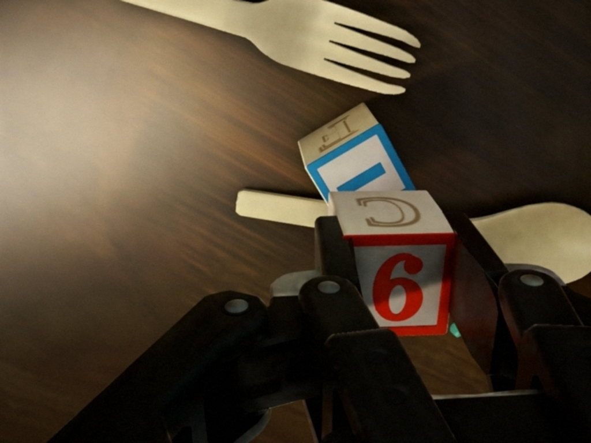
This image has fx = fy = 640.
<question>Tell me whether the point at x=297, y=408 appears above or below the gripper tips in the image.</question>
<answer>below</answer>
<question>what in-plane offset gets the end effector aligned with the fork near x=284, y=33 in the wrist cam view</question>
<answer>left by 2.5 cm, then up by 4.7 cm</answer>
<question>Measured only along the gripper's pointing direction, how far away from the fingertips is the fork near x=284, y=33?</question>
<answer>7.4 cm</answer>
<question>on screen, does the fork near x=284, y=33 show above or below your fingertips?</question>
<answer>above</answer>
